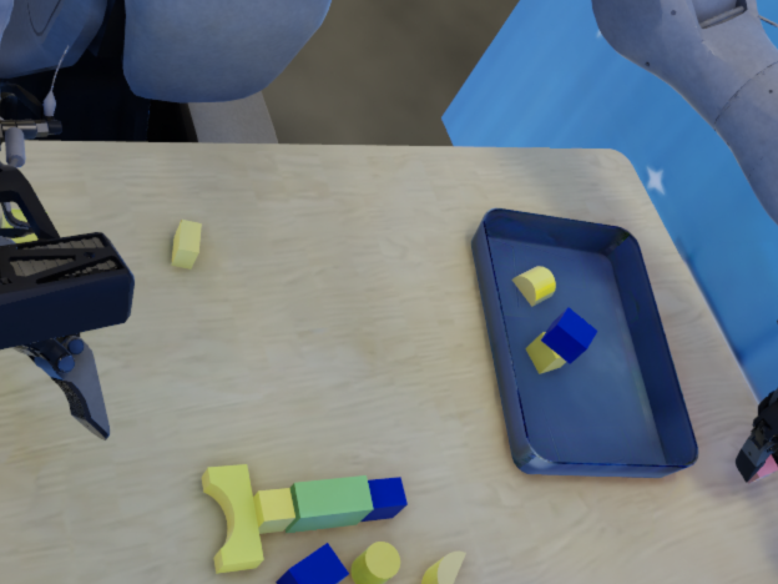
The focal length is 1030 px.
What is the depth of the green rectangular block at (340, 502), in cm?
80.6
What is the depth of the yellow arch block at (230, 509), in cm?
74.8
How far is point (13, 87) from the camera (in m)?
0.523
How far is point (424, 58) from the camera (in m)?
2.324
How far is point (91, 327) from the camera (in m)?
0.413
